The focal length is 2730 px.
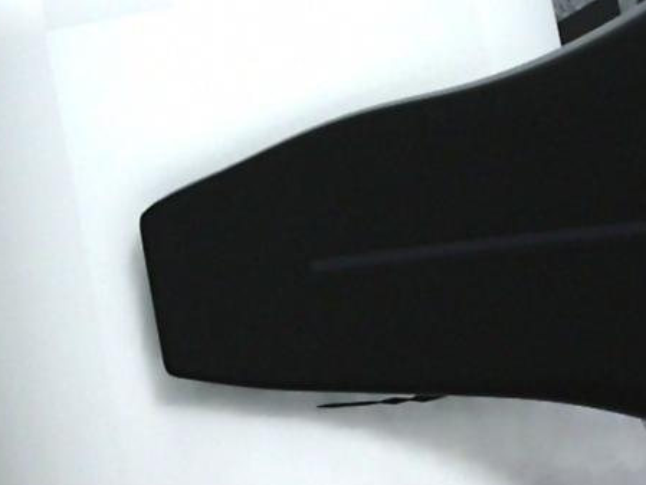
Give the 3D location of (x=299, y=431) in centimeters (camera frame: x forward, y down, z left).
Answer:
(32.7, 2.3, 0.3)

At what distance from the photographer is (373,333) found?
315 mm

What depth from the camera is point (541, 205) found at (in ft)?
1.00

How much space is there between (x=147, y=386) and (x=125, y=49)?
0.04 m

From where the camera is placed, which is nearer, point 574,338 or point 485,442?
point 574,338

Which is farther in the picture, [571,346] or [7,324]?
[7,324]

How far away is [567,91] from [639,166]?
0.45 inches

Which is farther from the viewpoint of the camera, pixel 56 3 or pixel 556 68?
pixel 56 3

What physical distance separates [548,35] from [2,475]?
0.296 feet

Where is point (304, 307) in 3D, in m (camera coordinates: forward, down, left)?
(0.316, 0.007, 0.002)

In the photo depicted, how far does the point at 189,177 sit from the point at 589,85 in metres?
0.05

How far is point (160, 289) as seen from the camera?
1.046ft

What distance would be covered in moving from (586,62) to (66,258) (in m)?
0.07

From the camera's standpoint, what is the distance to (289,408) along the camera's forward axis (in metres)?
0.33

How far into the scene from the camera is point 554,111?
0.30 metres

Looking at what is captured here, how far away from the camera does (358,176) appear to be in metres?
0.31

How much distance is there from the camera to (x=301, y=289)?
0.32 meters

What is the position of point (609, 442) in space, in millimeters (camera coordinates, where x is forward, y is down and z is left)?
(350, 26, -37)

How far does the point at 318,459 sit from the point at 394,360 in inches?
0.79

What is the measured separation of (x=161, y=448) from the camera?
0.33 m

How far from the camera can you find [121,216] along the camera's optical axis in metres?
0.33
